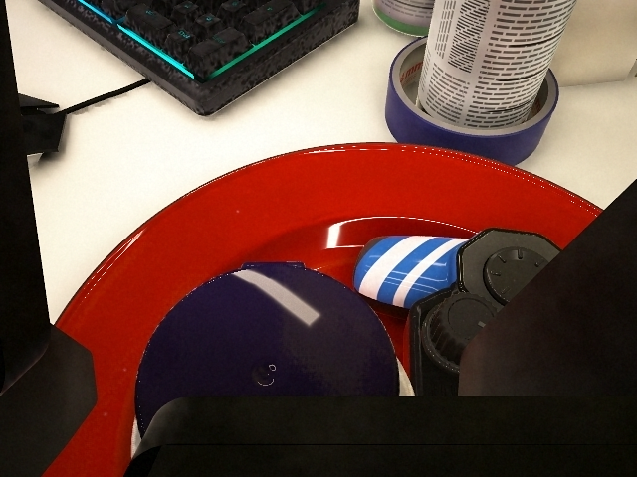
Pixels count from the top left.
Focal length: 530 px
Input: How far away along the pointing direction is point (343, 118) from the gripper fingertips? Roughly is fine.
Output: Depth-wise, along the approach, point (343, 118) lies in front of the fingers by 0.21 meters.
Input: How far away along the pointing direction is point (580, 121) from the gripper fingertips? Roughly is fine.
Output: Depth-wise, along the approach, point (580, 121) lies in front of the fingers by 0.20 meters.
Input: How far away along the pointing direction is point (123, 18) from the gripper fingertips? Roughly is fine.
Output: Depth-wise, along the approach, point (123, 18) lies in front of the fingers by 0.25 meters.
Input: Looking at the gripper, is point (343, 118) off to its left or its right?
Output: Point (343, 118) lies to the gripper's right.
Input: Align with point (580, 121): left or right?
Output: For alignment with point (580, 121), the direction of travel is right.
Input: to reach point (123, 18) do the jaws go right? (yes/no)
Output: no
